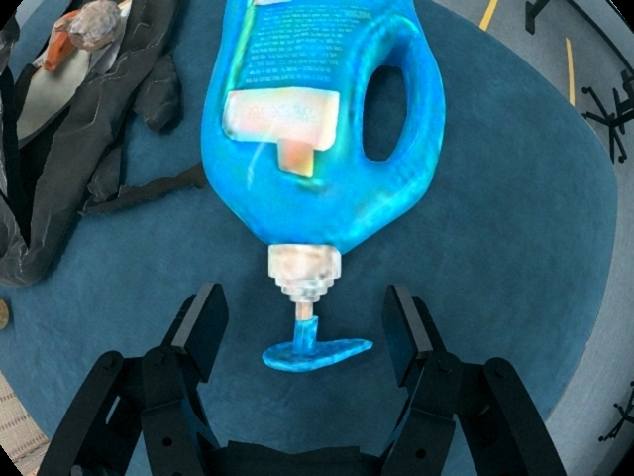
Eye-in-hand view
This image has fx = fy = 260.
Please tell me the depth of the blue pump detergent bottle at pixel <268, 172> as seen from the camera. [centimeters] The estimated depth of the blue pump detergent bottle at pixel <268, 172> from the camera is 10.5cm.
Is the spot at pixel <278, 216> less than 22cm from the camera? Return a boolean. true
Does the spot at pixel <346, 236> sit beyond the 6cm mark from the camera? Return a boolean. true
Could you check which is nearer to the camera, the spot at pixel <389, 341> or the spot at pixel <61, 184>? Checking the spot at pixel <389, 341> against the spot at pixel <61, 184>, the one with less depth is the spot at pixel <389, 341>.
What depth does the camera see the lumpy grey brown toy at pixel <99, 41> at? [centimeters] From the look of it, the lumpy grey brown toy at pixel <99, 41> is 14.0cm from the camera.
